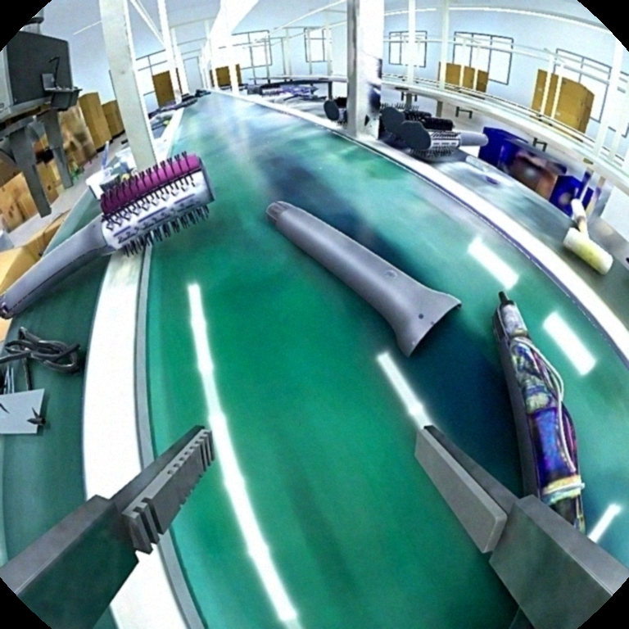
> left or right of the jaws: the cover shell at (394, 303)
right
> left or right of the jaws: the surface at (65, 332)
left
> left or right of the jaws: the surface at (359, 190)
right
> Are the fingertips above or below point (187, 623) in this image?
above
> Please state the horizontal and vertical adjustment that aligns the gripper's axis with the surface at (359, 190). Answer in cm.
6.3 right / 21.9 up
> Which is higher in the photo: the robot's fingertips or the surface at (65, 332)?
the surface at (65, 332)
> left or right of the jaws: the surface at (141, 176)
left
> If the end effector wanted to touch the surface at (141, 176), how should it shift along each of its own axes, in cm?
18.0 left / 19.0 up / 14.0 forward
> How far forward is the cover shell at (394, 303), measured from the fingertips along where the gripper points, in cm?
11.7
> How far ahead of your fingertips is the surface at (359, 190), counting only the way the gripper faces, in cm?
27.6
